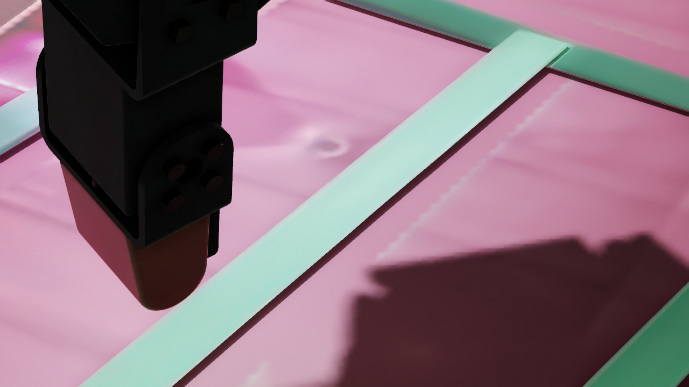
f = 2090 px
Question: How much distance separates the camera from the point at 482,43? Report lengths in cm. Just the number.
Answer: 56.9

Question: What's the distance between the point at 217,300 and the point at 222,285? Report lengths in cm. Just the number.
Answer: 0.6

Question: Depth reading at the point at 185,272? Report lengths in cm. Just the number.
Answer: 40.3

